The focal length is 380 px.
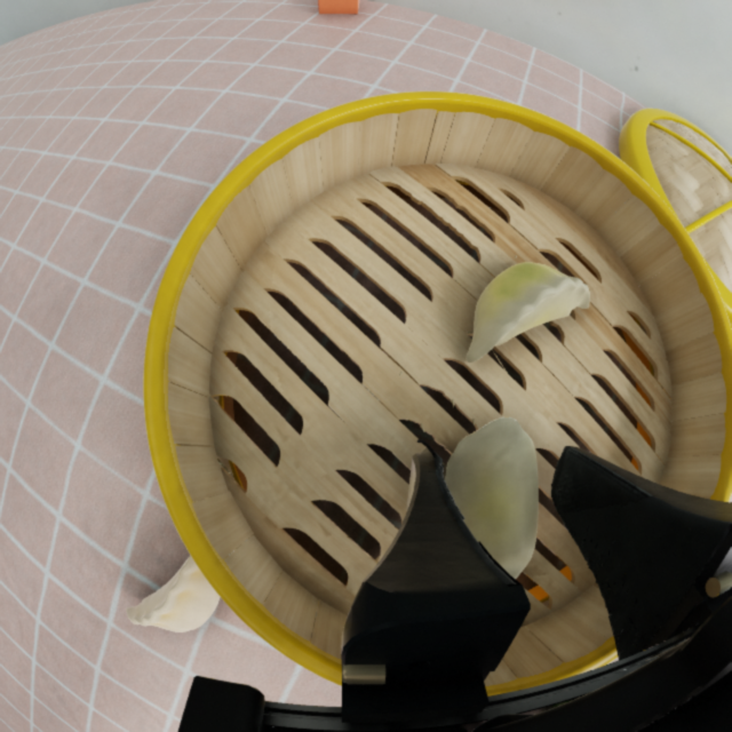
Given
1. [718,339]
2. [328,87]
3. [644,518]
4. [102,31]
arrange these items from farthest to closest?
[102,31] → [328,87] → [718,339] → [644,518]

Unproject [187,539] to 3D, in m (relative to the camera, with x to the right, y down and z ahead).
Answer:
(-0.045, 0.044, 0.081)

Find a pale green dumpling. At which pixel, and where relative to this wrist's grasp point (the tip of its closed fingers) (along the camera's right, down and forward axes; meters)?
(525, 299), offset (0.008, -0.057, 0.000)

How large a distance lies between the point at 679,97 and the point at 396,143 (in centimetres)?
33.8

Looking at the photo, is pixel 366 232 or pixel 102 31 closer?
pixel 366 232

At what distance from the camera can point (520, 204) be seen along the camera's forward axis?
0.15 meters

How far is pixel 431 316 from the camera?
14.0 cm

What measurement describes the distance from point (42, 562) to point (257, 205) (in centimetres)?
21.3

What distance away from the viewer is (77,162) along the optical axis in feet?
0.61

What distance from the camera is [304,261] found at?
14.3cm

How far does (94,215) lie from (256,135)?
0.11 meters

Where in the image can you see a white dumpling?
(193, 603)

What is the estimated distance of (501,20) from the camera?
0.23 m

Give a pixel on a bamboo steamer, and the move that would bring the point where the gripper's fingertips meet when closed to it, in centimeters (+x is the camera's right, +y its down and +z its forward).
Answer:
(531, 176), offset (3.4, -12.5, 3.7)

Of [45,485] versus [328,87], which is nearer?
[45,485]

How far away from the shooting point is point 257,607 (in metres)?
0.08

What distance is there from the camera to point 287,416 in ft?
0.51

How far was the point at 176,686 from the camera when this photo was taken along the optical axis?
0.12m

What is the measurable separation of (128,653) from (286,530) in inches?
4.65

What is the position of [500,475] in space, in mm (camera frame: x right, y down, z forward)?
(39, 32, 103)
